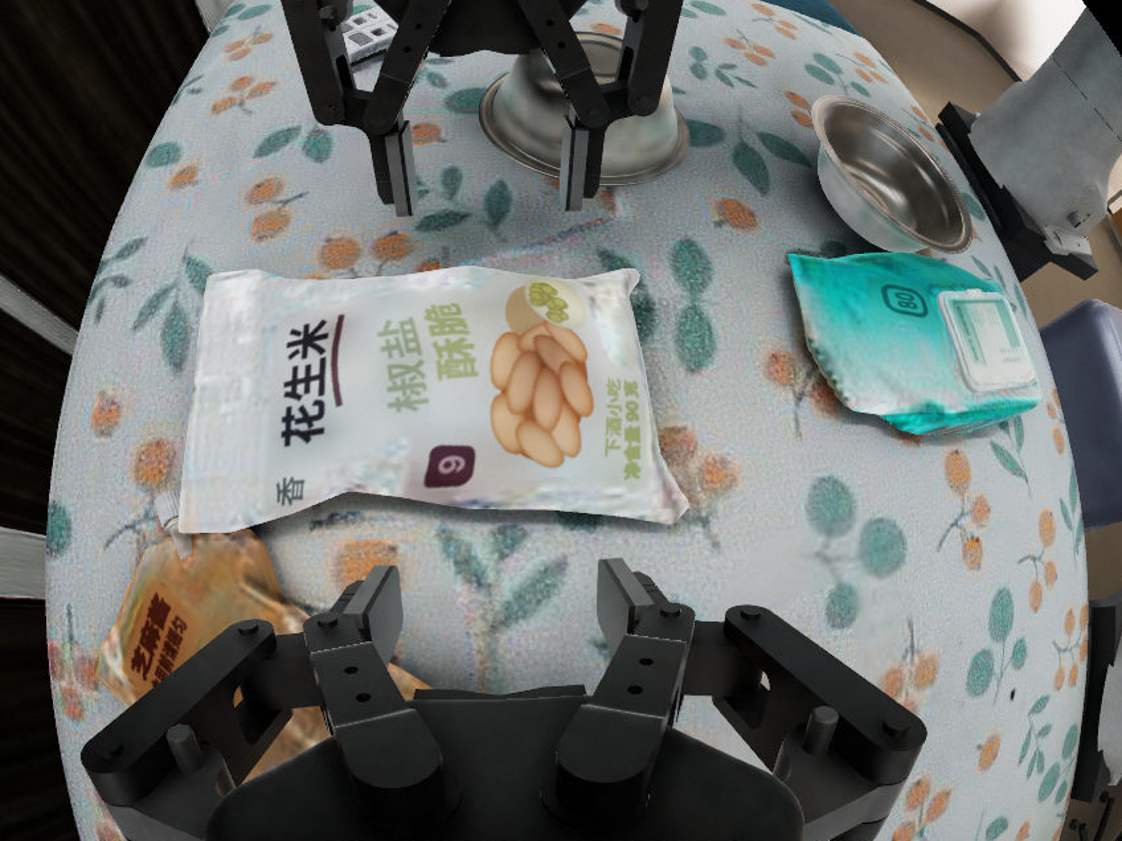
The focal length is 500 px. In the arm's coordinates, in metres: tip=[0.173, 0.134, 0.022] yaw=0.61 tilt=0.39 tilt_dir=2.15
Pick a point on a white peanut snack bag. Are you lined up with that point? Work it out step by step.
White peanut snack bag: pixel (494, 372)
Spot straight below the gripper: (498, 589)
Offset right in the image ≈ 0.000 m
Offset up in the image ≈ 0.072 m
Image right, in the arm's axes = (cos(yaw), sin(yaw)) = (cos(0.61), sin(0.61)) = (0.820, 0.573)
Image up, in the arm's axes = (-sin(yaw), cos(yaw)) = (-0.573, 0.820)
Move = offset right × image right + offset up × image up = 0.000 × (0.820, 0.573) + 0.072 × (-0.573, 0.820) = (-0.041, 0.059) m
Goal = tip + move = (0.173, 0.134) + (-0.041, 0.059) = (0.132, 0.193) m
Length of the move = √((-0.041)² + 0.059²) = 0.072 m
Lined up (within 0.02 m)? 0.072 ≥ 0.02, so no
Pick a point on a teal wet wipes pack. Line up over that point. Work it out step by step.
Teal wet wipes pack: pixel (954, 333)
Spot straight below the gripper: (498, 589)
Offset right in the image ≈ 0.244 m
Offset up in the image ≈ 0.104 m
Image right, in the arm's axes = (cos(yaw), sin(yaw)) = (cos(0.61), sin(0.61)) = (0.820, 0.573)
Image up, in the arm's axes = (-sin(yaw), cos(yaw)) = (-0.573, 0.820)
Move = offset right × image right + offset up × image up = 0.244 × (0.820, 0.573) + 0.104 × (-0.573, 0.820) = (0.140, 0.225) m
Goal = tip + move = (0.173, 0.134) + (0.140, 0.225) = (0.313, 0.359) m
Length of the move = √(0.140² + 0.225²) = 0.265 m
Lined up before the move (within 0.02 m)? 0.265 ≥ 0.02, so no
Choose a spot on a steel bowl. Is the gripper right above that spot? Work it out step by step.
Steel bowl: pixel (885, 155)
Spot straight below the gripper: (498, 589)
Offset right in the image ≈ 0.281 m
Offset up in the image ≈ 0.260 m
Image right, in the arm's axes = (cos(yaw), sin(yaw)) = (cos(0.61), sin(0.61)) = (0.820, 0.573)
Image up, in the arm's axes = (-sin(yaw), cos(yaw)) = (-0.573, 0.820)
Move = offset right × image right + offset up × image up = 0.281 × (0.820, 0.573) + 0.260 × (-0.573, 0.820) = (0.081, 0.374) m
Goal = tip + move = (0.173, 0.134) + (0.081, 0.374) = (0.254, 0.508) m
Length of the move = √(0.081² + 0.374²) = 0.383 m
Lined up (within 0.02 m)? 0.383 ≥ 0.02, so no
